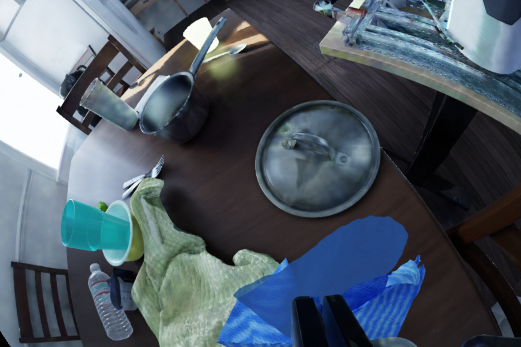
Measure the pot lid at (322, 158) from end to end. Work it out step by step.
Actual size ≈ 19.1 cm
Opposite edges: (255, 158), (380, 158)
Size in the image = 380 − 255 = 125 px
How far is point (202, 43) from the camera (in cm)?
53.2
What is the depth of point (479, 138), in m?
0.841
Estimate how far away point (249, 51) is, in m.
0.498
